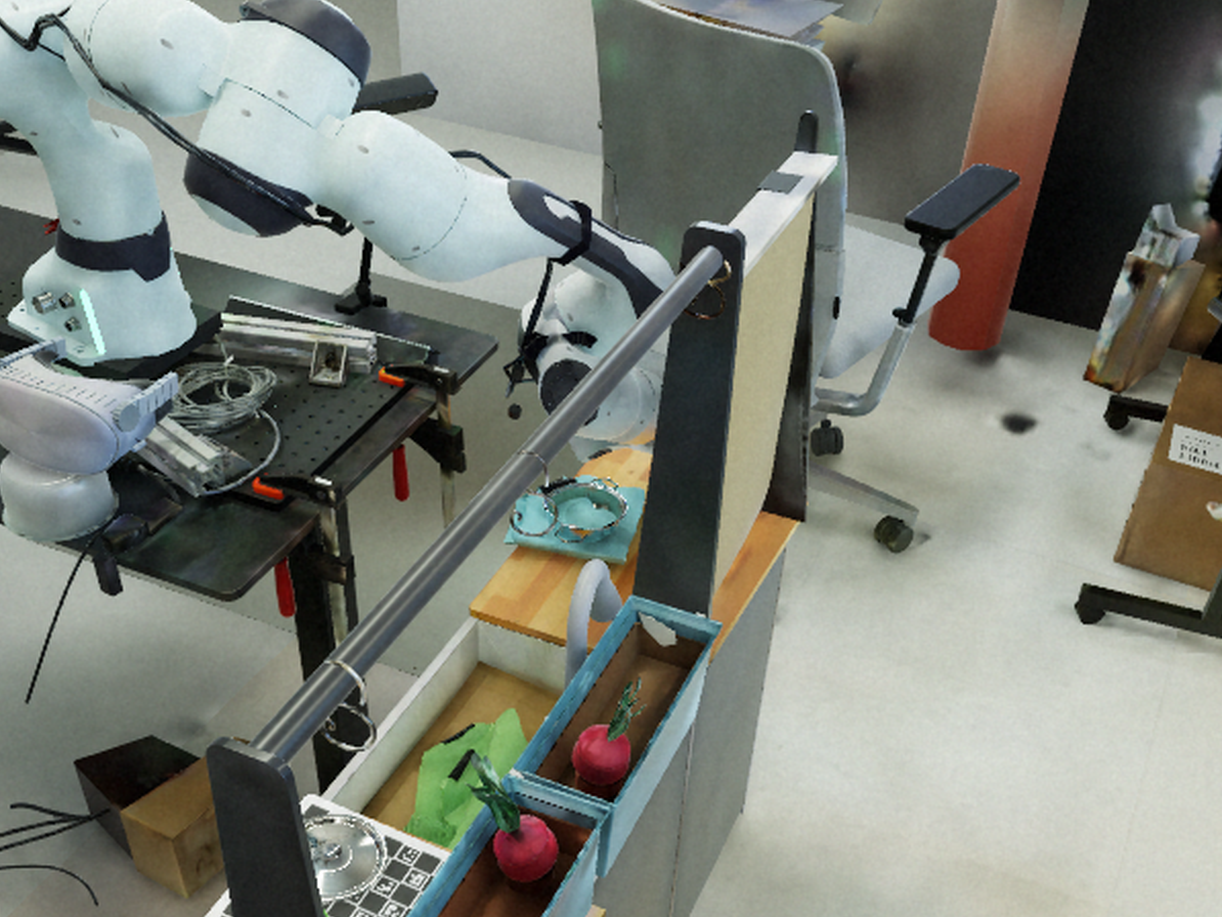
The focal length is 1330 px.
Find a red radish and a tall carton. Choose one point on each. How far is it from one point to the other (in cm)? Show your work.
Red radish: at (611, 758), depth ≈ 116.4 cm
Tall carton: at (1155, 287), depth ≈ 290.8 cm
Gap across the image ≈ 148.7 cm
Depth gap = 290.8 − 116.4 = 174.4 cm
Total distance = √(gap across the image² + depth gap²) = √(148.7² + 174.4²) = 229.2 cm
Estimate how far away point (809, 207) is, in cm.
143.4
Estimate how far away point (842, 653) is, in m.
2.372
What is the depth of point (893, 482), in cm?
278.5
